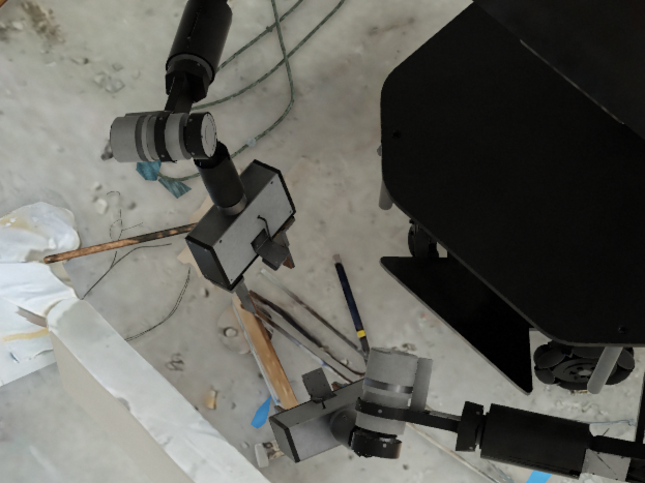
Report the depth value at the surface at column 439, row 289. (Unit: m) Digits only. 2.23
Are the camera and the long rusty metal strip @ column 158, row 235 separated by more than 4 m? (Y/N) N
Given the surface at column 639, row 459 and the rope @ column 170, row 182, return the one closer to the camera. surface at column 639, row 459
Which sits in front relative to the camera, the surface at column 596, row 53 or the surface at column 1, row 262? surface at column 596, row 53
Can you tell if the surface at column 501, row 174 is more than 1 m away from the camera? (Y/N) Y
i need the depth for the surface at column 495, row 242
(Unit: m) Digits only. 2.05
